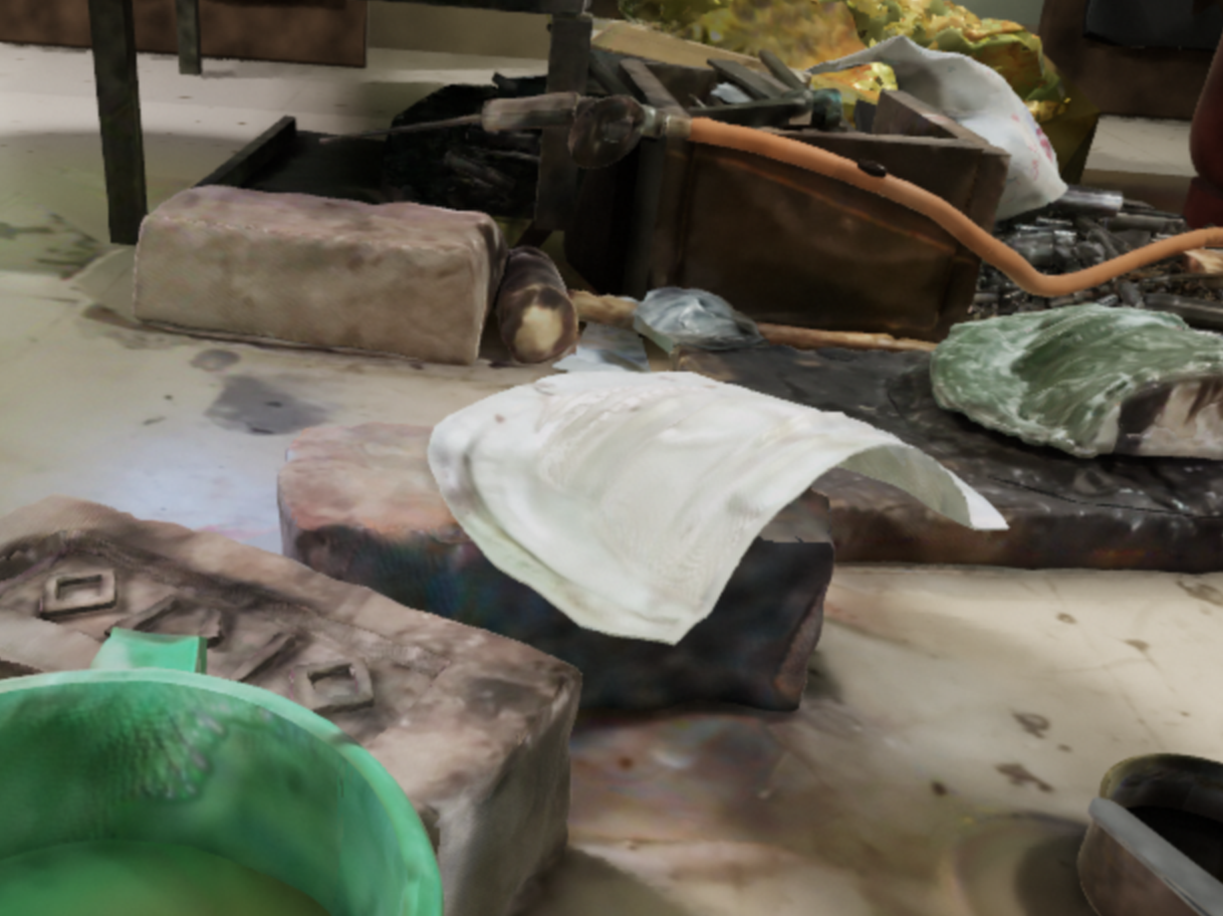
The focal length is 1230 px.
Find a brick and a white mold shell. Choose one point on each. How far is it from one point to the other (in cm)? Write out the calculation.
Brick: pixel (402, 306), depth ≈ 87.0 cm
White mold shell: pixel (527, 463), depth ≈ 53.4 cm
Difference across the image ≈ 16.4 cm
Depth difference = 87.0 − 53.4 = 33.6 cm
Straight-line distance = √(difference across the image² + depth difference²) = √(16.4² + 33.6²) = 37.4 cm
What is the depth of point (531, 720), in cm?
39.8
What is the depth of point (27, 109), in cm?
156.3
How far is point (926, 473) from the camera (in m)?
0.507
